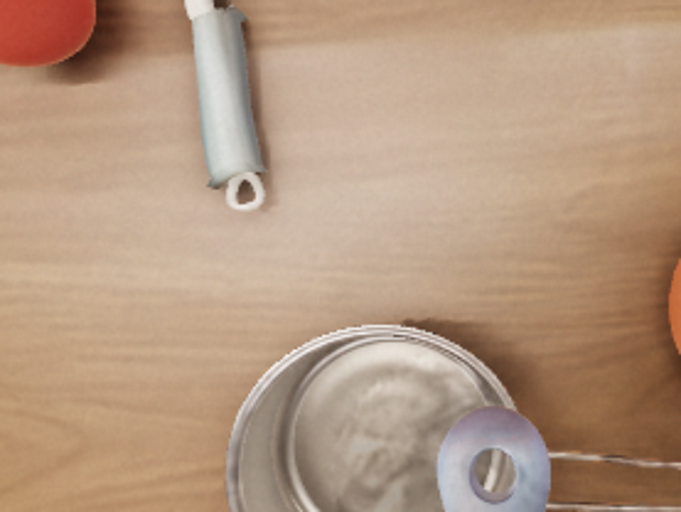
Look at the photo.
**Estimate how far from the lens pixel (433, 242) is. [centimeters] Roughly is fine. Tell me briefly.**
The depth of pixel (433, 242) is 19 cm.

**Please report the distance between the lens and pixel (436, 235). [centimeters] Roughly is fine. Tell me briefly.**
The distance from the camera to pixel (436, 235) is 19 cm.

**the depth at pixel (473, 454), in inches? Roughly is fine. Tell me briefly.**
Looking through the camera, pixel (473, 454) is about 4 in away.

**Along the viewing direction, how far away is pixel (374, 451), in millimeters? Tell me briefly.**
Measured from the camera, pixel (374, 451) is 197 mm away.

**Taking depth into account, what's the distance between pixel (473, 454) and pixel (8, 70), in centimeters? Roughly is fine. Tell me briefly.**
Taking depth into account, pixel (473, 454) and pixel (8, 70) are 23 cm apart.

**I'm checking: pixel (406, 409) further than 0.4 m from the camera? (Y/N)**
N

